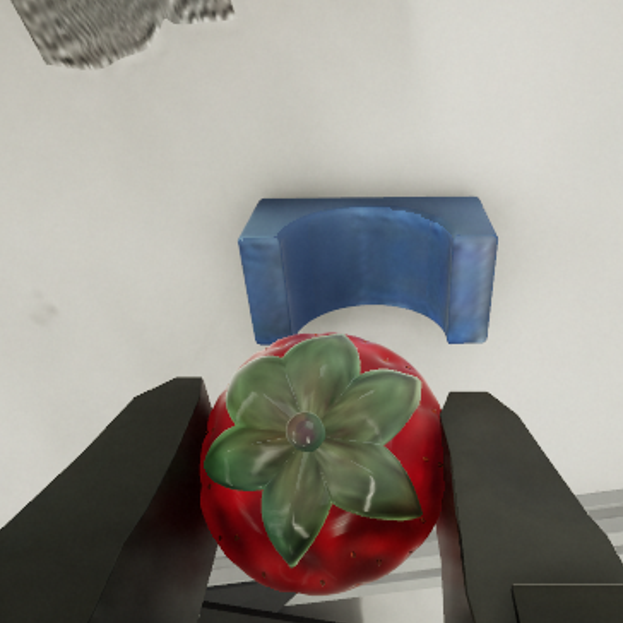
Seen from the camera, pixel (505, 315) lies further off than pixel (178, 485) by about 0.08 m.
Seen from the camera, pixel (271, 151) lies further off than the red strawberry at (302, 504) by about 0.08 m.
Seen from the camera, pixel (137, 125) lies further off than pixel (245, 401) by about 0.07 m.
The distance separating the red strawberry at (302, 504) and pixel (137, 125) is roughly 0.11 m.
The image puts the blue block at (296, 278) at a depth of 0.14 m.
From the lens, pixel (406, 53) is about 0.13 m away.
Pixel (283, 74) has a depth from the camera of 0.13 m.
